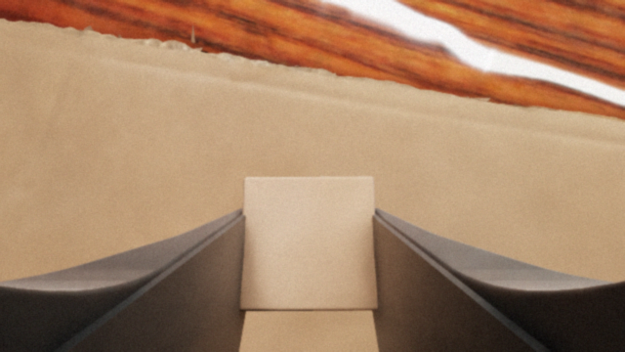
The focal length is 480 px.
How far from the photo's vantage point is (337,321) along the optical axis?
20.7 cm

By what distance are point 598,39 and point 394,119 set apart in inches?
4.63

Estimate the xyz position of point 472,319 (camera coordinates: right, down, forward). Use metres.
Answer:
(0.015, 0.014, 0.046)

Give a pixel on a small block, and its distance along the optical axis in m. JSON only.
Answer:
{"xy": [330, 251], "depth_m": 0.103}

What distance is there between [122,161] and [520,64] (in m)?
0.202

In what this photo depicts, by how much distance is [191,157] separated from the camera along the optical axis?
0.226 m

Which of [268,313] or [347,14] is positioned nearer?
[268,313]

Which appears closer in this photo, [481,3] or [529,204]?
[529,204]

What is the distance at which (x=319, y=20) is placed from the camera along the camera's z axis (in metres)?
0.253

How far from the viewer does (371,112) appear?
0.767ft

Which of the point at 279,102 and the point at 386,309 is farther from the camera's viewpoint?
the point at 279,102

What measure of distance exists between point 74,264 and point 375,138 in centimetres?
14.8

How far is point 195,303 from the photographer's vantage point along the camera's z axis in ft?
0.219

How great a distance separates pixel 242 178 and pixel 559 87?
164mm

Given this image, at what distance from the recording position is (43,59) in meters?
0.240

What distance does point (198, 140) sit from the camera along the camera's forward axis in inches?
9.01

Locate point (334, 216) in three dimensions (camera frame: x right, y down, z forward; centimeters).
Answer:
(0.5, 0.9, 10.5)

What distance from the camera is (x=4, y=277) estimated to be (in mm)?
213
